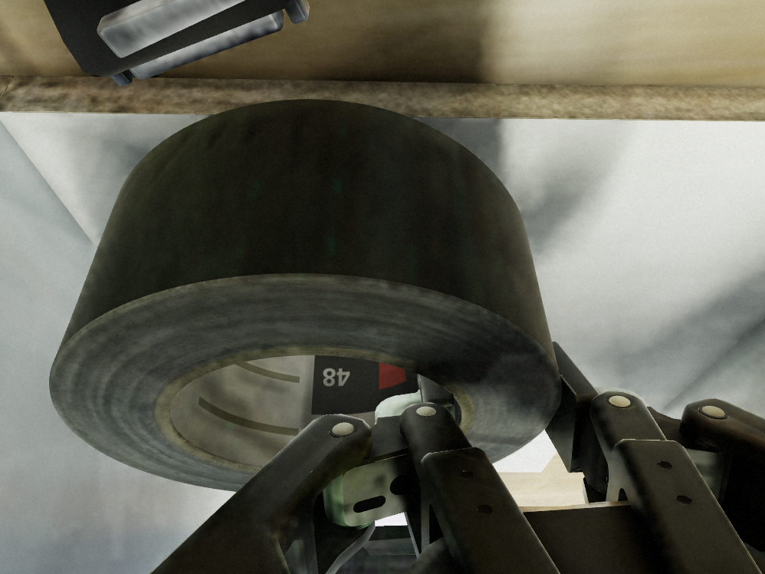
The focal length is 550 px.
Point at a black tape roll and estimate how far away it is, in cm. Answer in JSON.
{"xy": [197, 309], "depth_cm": 10.2}
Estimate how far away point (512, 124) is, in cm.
16.0
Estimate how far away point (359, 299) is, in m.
0.102
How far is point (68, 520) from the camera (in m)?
0.188
